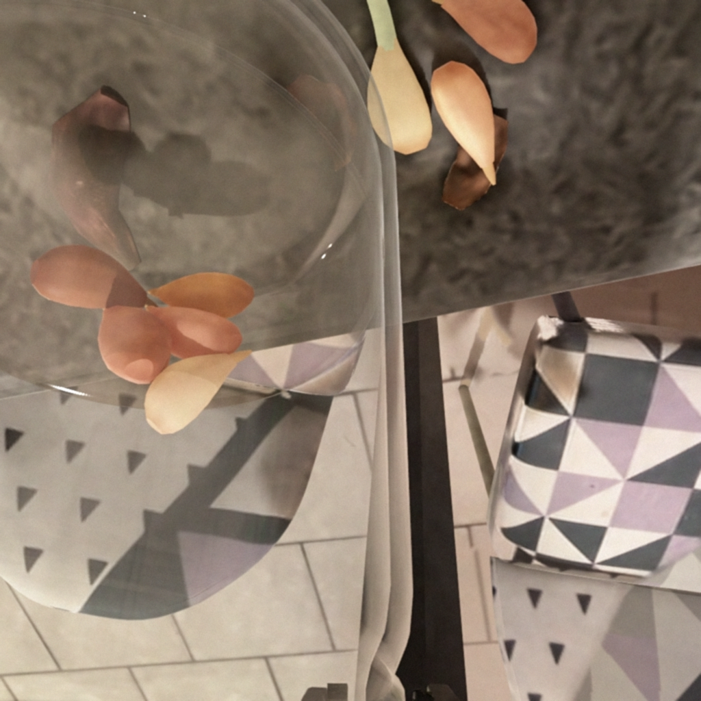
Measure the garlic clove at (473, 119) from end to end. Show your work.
Actual size: about 2.6 cm
Edge pixels: (443, 65), (494, 158)
Size in pixels = sqrt((494 - 443)^2 + (158 - 65)^2) = 106 px
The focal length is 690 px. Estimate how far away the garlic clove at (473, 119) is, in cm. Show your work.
Depth = focal length * actual size / size in pixels = 690 * 2.6 / 106 = 16.9 cm
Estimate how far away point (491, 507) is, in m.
0.685
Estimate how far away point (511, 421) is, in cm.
63.3
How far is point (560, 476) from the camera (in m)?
0.617
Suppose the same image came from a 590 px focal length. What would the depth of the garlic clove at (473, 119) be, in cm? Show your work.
Depth = focal length * actual size / size in pixels = 590 * 2.6 / 106 = 14.5 cm
